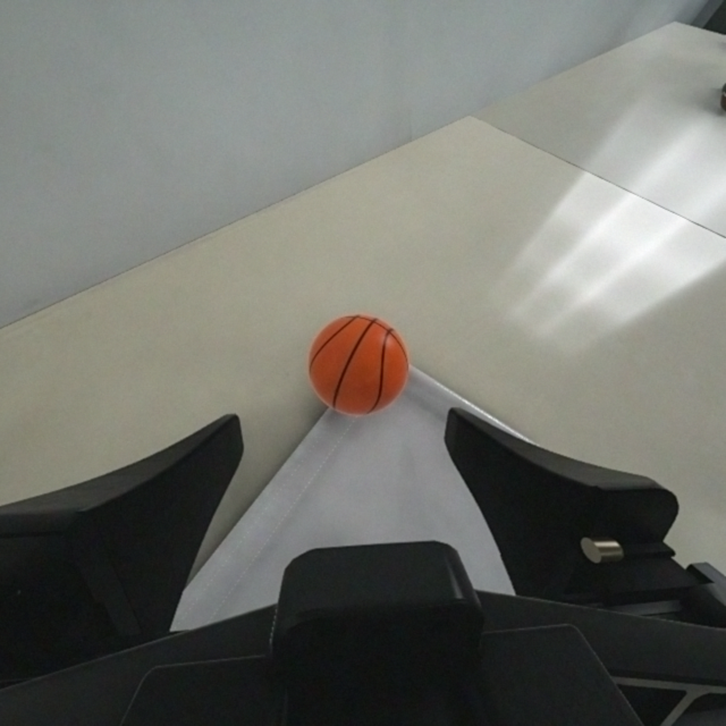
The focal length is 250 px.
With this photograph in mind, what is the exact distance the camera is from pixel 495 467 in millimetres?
91

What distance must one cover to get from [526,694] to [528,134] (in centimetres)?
62.2

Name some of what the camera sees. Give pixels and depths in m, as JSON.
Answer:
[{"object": "orange ball", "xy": [376, 372], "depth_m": 0.124}]

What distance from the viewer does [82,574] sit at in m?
0.05

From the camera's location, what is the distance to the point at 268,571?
13.7 centimetres

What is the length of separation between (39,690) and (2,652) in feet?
0.08

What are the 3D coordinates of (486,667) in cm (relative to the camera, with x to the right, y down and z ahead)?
(1.3, 3.3, 2.7)

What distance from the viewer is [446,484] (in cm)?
16.3

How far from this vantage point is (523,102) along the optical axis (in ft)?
1.56

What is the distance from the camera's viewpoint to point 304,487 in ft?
0.51

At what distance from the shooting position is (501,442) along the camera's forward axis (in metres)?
0.09

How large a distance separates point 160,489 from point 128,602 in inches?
0.90

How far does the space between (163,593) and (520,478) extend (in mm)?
106

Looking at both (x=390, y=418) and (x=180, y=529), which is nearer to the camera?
(x=180, y=529)

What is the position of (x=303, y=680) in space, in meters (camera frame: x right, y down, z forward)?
(-0.006, 0.033, 0.026)

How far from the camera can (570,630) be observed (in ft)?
0.10

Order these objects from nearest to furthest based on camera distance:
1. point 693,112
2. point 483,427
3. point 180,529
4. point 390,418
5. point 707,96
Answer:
point 180,529, point 483,427, point 390,418, point 693,112, point 707,96

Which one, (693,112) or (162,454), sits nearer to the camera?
(162,454)
